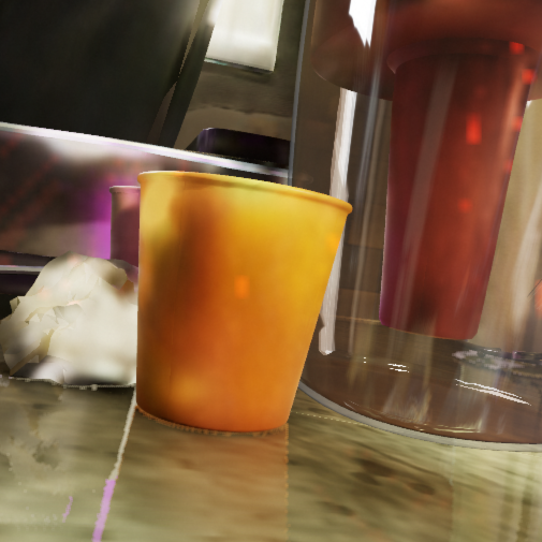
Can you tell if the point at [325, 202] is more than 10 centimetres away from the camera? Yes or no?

Yes.

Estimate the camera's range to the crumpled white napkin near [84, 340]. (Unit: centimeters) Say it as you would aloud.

Twenty-five centimetres.

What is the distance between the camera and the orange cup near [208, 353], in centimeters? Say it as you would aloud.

Twenty-one centimetres.

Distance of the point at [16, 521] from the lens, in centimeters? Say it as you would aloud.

Thirteen centimetres.

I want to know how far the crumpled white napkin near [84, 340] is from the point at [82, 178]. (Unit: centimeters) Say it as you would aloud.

Fifteen centimetres.

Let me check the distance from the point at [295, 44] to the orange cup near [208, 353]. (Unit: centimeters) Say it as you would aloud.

Fifty-eight centimetres.

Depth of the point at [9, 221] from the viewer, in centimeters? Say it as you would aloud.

Thirty-six centimetres.

